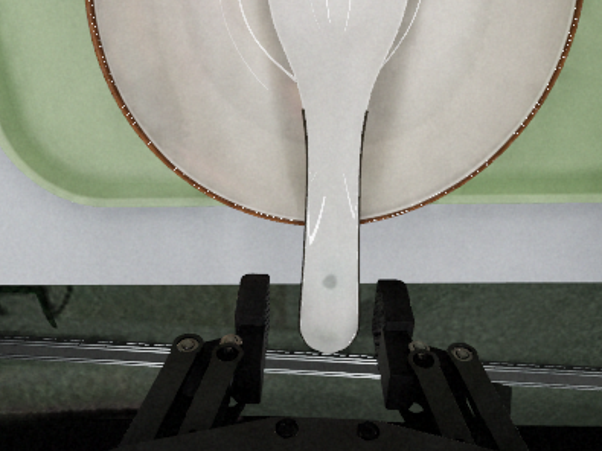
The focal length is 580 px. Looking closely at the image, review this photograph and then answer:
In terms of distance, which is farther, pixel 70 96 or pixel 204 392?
pixel 70 96

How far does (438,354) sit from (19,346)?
1.170m

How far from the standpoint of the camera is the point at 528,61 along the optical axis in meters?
0.154

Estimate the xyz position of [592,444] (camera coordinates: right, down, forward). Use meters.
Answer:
(0.538, 0.404, 1.046)

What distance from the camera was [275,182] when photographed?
0.576 feet

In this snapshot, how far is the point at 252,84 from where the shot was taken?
0.634ft

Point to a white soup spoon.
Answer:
(345,9)

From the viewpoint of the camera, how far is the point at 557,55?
0.143m

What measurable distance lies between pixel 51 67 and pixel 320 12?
10.1 centimetres

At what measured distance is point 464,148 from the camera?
6.53 inches

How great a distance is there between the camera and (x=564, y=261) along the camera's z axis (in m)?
0.251

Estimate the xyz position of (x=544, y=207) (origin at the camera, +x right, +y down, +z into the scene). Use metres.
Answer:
(0.101, -0.007, 0.237)

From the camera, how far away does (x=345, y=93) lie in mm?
171

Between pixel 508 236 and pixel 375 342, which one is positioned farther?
pixel 508 236

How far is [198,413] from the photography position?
0.120 metres

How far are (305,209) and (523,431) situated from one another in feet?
3.540

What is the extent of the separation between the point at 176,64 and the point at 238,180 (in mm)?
40

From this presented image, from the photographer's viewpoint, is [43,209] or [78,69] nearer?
[78,69]
